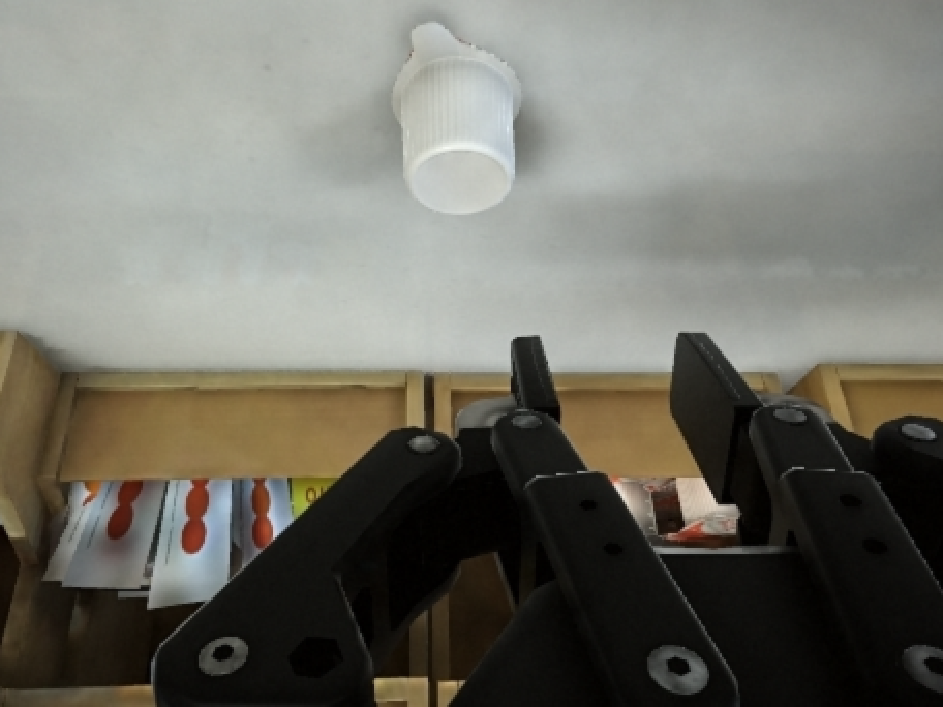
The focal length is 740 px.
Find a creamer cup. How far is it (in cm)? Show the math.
Pixel: (453, 176)
Endpoints: (445, 214), (461, 40)
Span in the image = sqrt((461 - 445)**2 + (214 - 40)**2) = 175 px
Physical span ~ 4.3 cm
Depth = focal length * physical span / span in the image = 740 * 4.3 / 175 = 18.2 cm
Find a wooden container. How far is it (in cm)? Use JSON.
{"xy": [274, 433], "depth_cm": 32.9}
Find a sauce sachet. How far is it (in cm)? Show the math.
Pixel: (197, 540)
Endpoints: (187, 603), (191, 479)
Span in the image = sqrt((191 - 187)**2 + (603 - 479)**2) = 124 px
Physical span ~ 5.1 cm
Depth = focal length * physical span / span in the image = 740 * 5.1 / 124 = 30.4 cm
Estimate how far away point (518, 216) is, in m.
0.244
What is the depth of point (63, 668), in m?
0.333
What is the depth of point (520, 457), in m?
0.115
